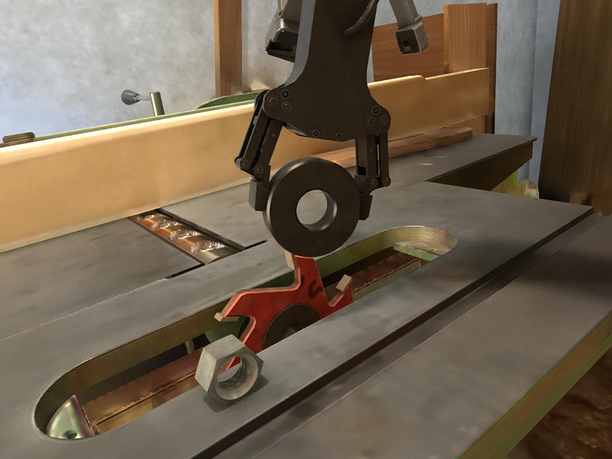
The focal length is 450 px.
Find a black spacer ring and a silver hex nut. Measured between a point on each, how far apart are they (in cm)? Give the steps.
Black spacer ring: at (322, 244), depth ≈ 31.1 cm
Silver hex nut: at (213, 364), depth ≈ 25.5 cm
Difference across the image ≈ 9.2 cm
Depth difference = 31.1 - 25.5 = 5.6 cm
Total distance = √(difference across the image² + depth difference²) = √(9.2² + 5.6²) = 10.8 cm
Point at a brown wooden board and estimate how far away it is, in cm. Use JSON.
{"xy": [406, 141], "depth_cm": 88.1}
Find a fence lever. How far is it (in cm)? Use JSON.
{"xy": [131, 96], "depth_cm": 95.4}
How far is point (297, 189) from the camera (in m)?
0.295
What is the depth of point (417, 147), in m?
0.863
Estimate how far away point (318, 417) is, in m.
0.249
